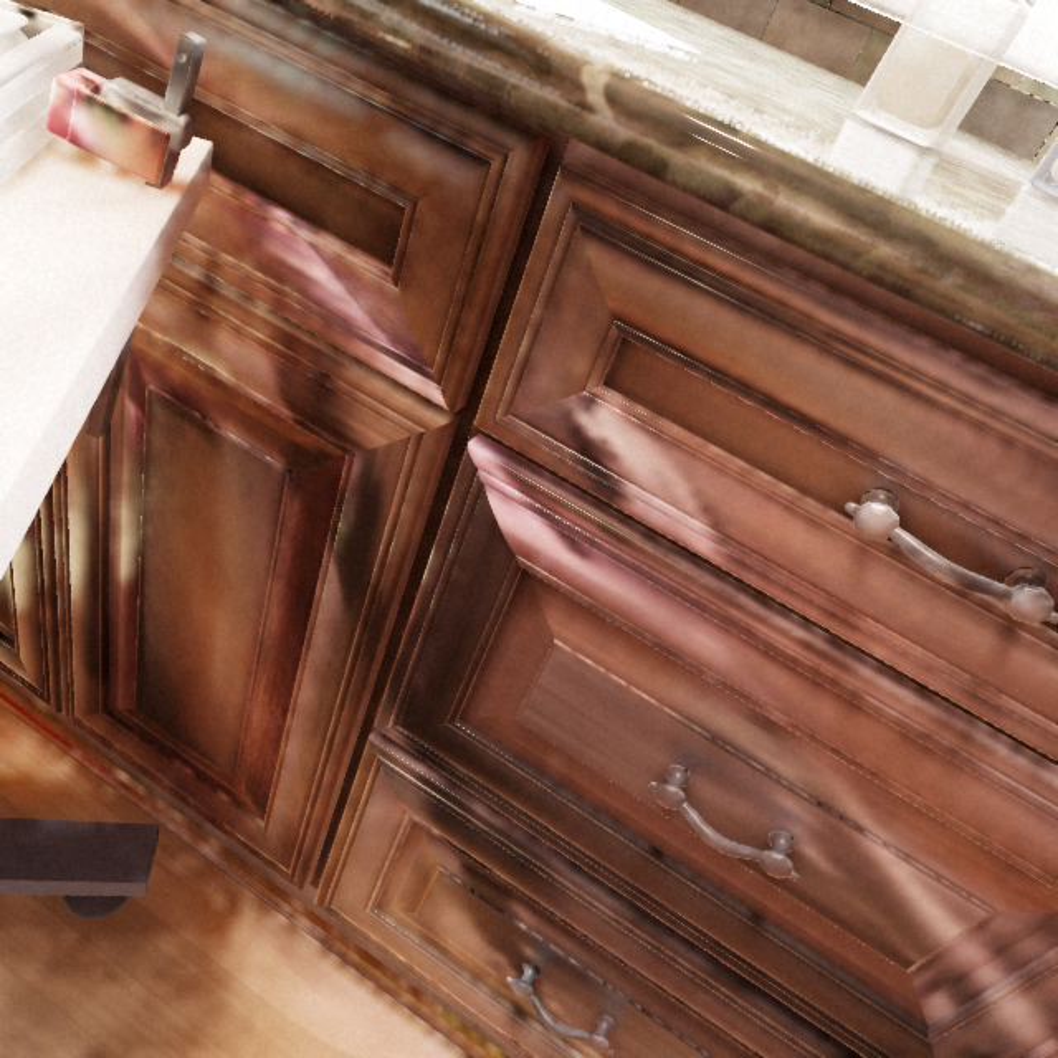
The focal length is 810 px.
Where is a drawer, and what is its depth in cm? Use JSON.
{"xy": [915, 443], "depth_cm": 37.1}
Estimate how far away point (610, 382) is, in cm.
43.3
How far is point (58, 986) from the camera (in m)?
0.803
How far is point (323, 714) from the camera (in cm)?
67.1
